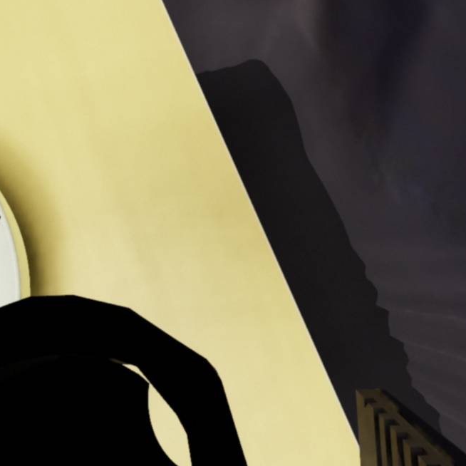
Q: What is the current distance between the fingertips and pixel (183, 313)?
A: 10 centimeters
